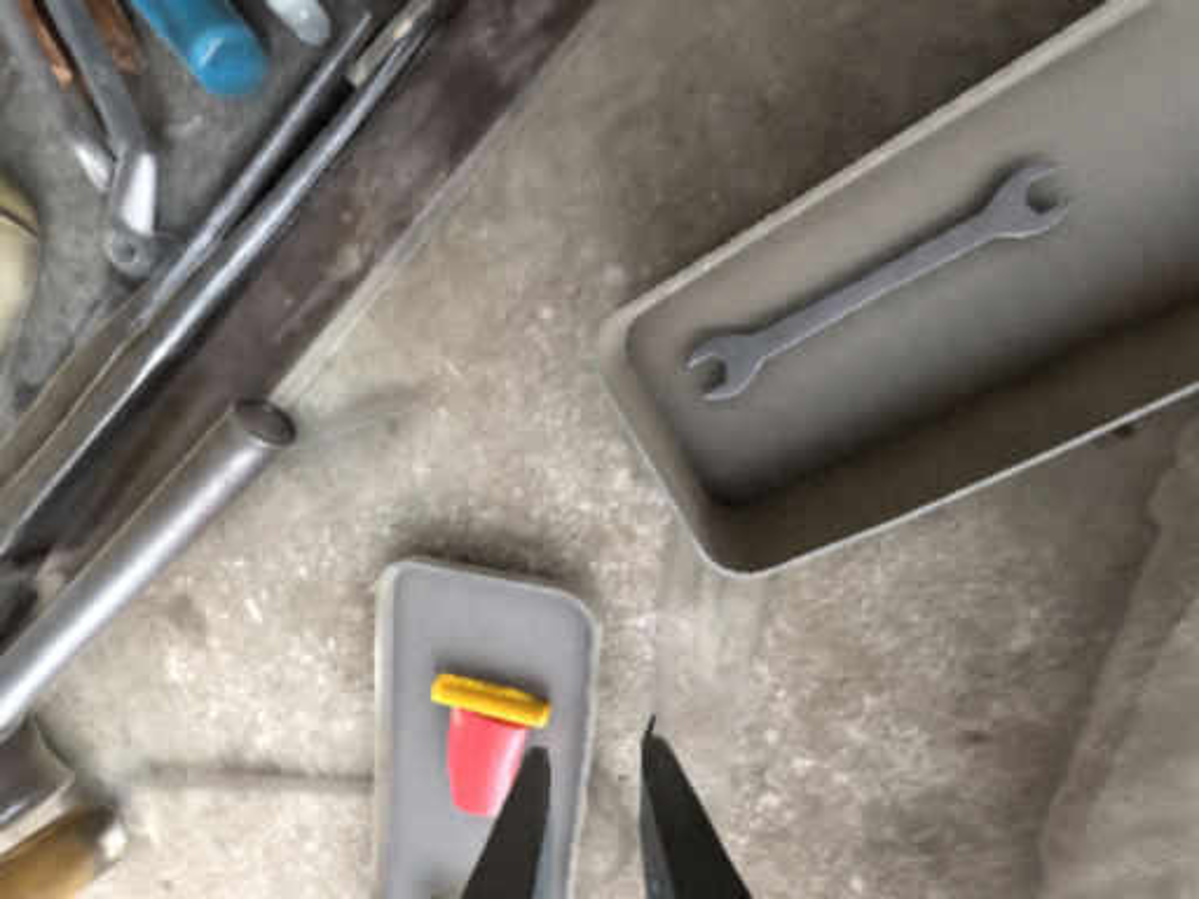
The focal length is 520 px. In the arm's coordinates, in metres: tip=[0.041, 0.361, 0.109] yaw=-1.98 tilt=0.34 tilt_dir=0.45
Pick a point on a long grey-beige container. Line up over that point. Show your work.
Long grey-beige container: at (773, 471)
Where the gripper would land: (658, 572)
Error right in the picture ≈ 0.036 m
Error up in the picture ≈ 0.038 m
Picture right, in the arm's axes = (cos(yaw), sin(yaw)) = (cos(-1.98), sin(-1.98)) = (-0.398, -0.917)
Picture up, in the arm's axes = (-sin(yaw), cos(yaw)) = (0.917, -0.398)
Move = error right × picture right + error up × picture up = 0.036 × (-0.398, -0.917) + 0.038 × (0.917, -0.398) = (0.021, -0.048) m
Goal = tip + move = (0.041, 0.361) + (0.021, -0.048) = (0.062, 0.313) m
Distance to move = √(0.021² + (-0.048)²) = 0.052 m
Already lined up (within 0.02 m)? 0.052 ≥ 0.02, so no
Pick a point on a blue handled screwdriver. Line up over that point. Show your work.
Blue handled screwdriver: at (211, 22)
Where the gripper would land: (658, 572)
Error right in the picture ≈ -0.143 m
Error up in the picture ≈ 0.179 m
Picture right, in the arm's axes = (cos(yaw), sin(yaw)) = (cos(-1.98), sin(-1.98)) = (-0.398, -0.917)
Picture up, in the arm's axes = (-sin(yaw), cos(yaw)) = (0.917, -0.398)
Move = error right × picture right + error up × picture up = -0.143 × (-0.398, -0.917) + 0.179 × (0.917, -0.398) = (0.221, 0.060) m
Goal = tip + move = (0.041, 0.361) + (0.221, 0.060) = (0.262, 0.421) m
Distance to move = √(0.221² + 0.060²) = 0.229 m
Already lined up (within 0.02 m)? 0.229 ≥ 0.02, so no
